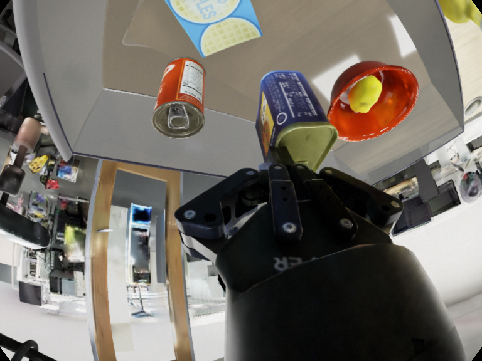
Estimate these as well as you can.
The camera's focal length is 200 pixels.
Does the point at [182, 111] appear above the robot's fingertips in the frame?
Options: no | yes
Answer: yes
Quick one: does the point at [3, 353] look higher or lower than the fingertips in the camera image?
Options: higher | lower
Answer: lower
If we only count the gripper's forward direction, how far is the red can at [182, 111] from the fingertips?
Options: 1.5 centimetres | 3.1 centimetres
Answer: 3.1 centimetres
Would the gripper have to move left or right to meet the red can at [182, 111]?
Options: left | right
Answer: left
